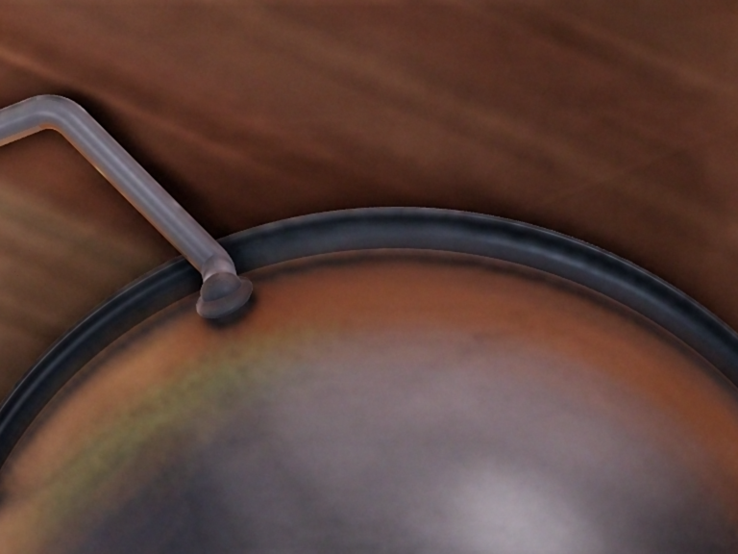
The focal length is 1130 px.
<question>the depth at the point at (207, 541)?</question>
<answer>It's roughly 8.6 cm from the lens.</answer>
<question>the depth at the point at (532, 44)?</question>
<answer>It's roughly 10.8 cm from the lens.</answer>
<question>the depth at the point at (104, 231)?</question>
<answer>It's roughly 11.1 cm from the lens.</answer>
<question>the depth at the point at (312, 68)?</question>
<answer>It's roughly 10.8 cm from the lens.</answer>
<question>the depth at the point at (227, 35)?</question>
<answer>It's roughly 10.8 cm from the lens.</answer>
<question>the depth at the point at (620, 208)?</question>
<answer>It's roughly 11.0 cm from the lens.</answer>
